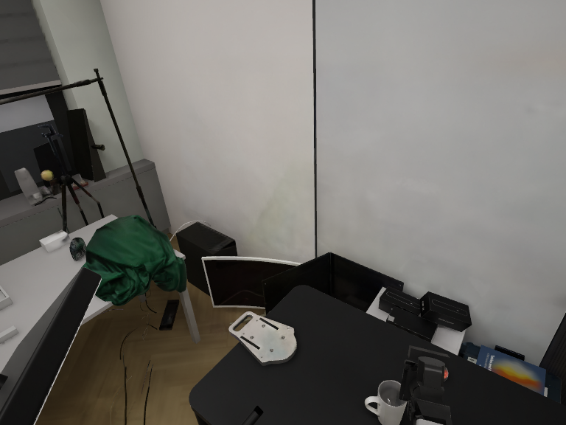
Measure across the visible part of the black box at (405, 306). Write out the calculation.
Actual span: about 19.6 cm
Edge pixels: (380, 296), (420, 313)
Span in pixels = sqrt((420 - 380)^2 + (313 - 296)^2) = 43 px
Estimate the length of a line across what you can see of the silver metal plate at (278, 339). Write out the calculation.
Actual span: about 16.7 cm
Edge pixels: (250, 352), (279, 323)
Span in pixels = sqrt((279 - 250)^2 + (352 - 323)^2) = 41 px
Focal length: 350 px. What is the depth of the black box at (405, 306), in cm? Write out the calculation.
Distance = focal length * actual span / span in pixels = 350 * 19.6 / 43 = 159.5 cm
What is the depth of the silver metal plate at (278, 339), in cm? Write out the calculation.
Distance = focal length * actual span / span in pixels = 350 * 16.7 / 41 = 142.6 cm
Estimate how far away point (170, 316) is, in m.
2.50
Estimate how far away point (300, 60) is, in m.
1.63
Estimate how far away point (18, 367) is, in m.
0.51
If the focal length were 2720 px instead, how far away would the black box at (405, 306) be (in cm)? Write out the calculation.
Distance = focal length * actual span / span in pixels = 2720 * 19.6 / 43 = 1239.8 cm
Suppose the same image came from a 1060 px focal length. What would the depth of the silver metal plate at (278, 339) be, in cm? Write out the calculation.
Distance = focal length * actual span / span in pixels = 1060 * 16.7 / 41 = 431.8 cm
